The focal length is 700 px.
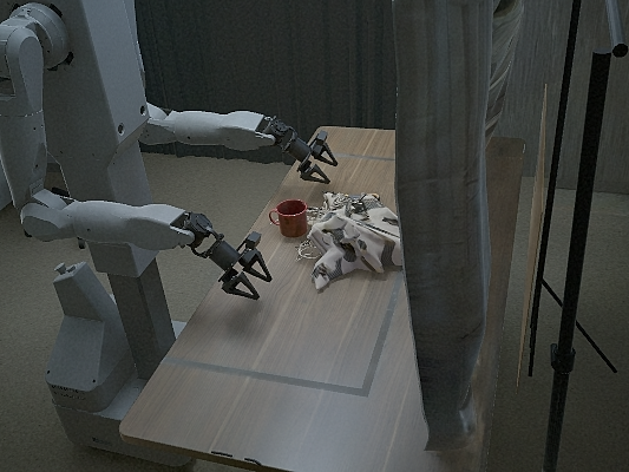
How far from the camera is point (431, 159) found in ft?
3.183

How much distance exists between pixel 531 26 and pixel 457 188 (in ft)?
8.867

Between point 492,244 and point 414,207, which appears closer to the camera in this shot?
point 414,207

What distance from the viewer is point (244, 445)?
1394 mm

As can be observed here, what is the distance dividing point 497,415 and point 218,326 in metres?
1.271

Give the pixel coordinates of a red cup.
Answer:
(289, 228)

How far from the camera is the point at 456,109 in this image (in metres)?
0.937

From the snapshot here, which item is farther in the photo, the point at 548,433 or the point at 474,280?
the point at 548,433

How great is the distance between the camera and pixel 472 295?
1.165 metres

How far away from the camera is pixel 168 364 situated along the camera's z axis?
1604 millimetres

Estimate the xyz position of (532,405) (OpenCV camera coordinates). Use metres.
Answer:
(0.788, 0.612, 2.534)

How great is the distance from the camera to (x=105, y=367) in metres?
2.331

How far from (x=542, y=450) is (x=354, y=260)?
1086 mm

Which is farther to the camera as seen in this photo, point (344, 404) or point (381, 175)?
point (381, 175)

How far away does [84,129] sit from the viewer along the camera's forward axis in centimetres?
185.1

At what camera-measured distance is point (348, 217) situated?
6.100 feet

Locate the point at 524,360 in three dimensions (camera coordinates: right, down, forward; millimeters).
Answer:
(814, 483, 2720)

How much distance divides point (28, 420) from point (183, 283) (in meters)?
0.934
